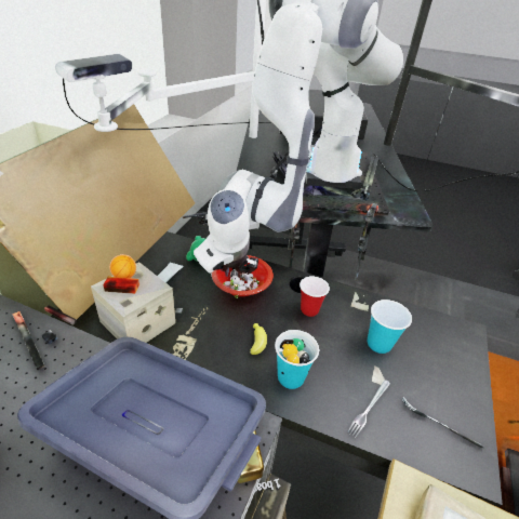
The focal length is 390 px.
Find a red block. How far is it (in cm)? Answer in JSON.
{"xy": [130, 288], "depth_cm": 92.9}
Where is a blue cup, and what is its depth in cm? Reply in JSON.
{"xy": [291, 375], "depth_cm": 86.1}
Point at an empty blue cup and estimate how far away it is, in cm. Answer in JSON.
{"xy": [381, 342], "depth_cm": 97.0}
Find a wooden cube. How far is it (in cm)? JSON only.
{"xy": [140, 324], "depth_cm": 93.7}
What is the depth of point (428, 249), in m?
2.658
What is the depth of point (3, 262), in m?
0.994
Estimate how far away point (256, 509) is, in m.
0.784
